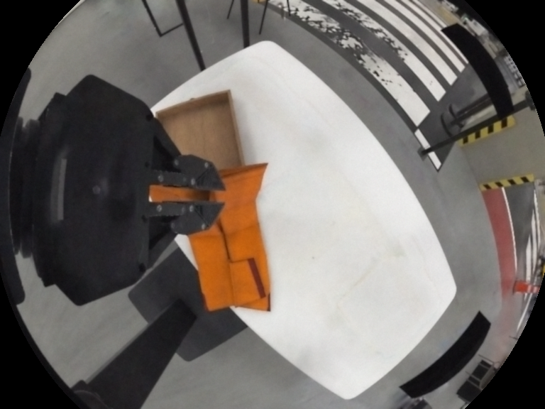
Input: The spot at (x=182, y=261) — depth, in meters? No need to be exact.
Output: approx. 0.88 m
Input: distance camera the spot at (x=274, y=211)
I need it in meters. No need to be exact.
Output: approx. 0.45 m
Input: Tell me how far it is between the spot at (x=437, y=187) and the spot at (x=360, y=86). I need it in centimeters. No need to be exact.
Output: approx. 113 cm
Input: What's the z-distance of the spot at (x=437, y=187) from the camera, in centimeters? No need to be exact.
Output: approx. 130 cm
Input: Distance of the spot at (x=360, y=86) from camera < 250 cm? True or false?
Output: true
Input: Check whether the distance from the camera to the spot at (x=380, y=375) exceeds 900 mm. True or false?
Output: false
